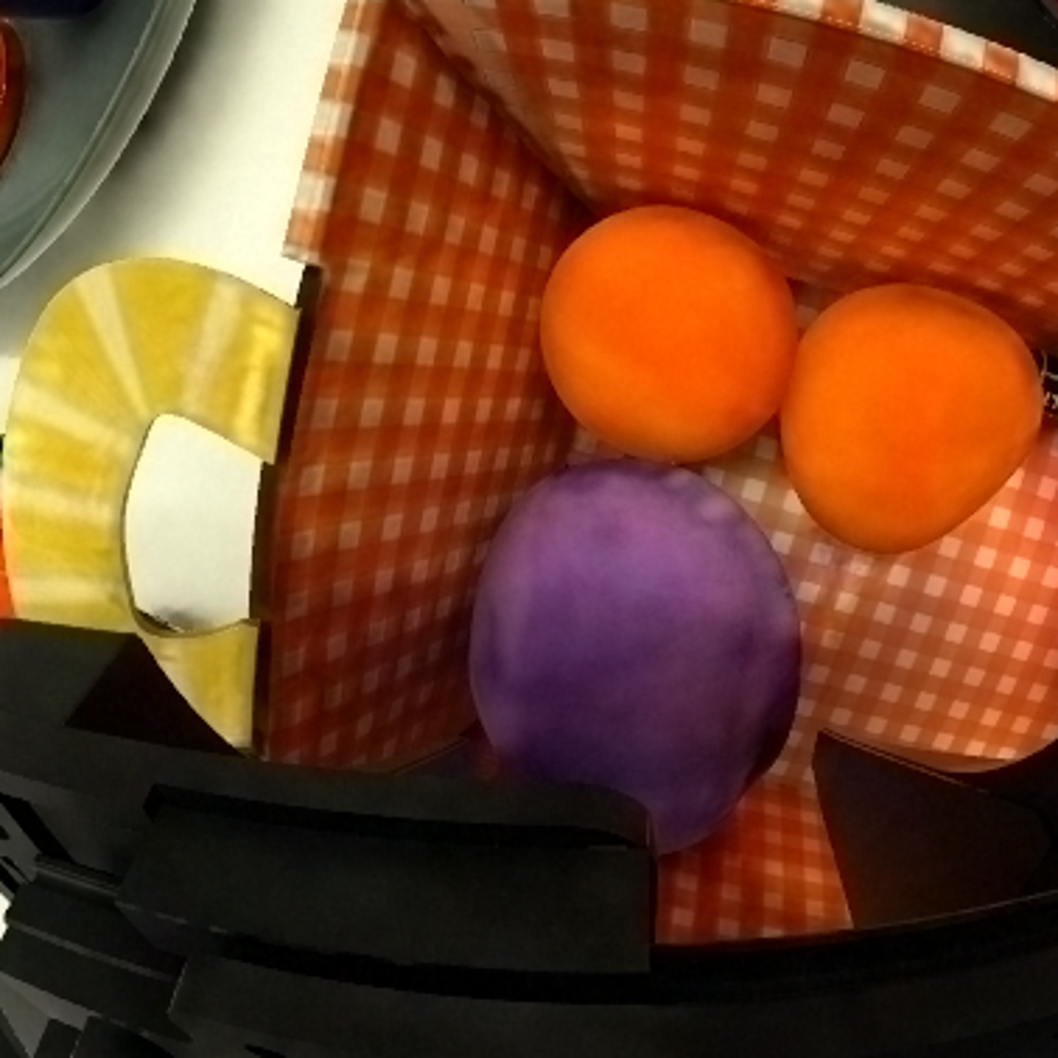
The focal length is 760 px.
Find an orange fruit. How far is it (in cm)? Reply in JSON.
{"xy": [659, 382], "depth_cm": 13.6}
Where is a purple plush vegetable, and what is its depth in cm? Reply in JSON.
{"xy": [594, 608], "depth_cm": 13.5}
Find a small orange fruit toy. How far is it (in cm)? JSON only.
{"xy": [874, 449], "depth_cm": 13.1}
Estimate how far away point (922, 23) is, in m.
0.08
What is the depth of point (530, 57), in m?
0.10
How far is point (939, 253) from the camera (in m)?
0.13
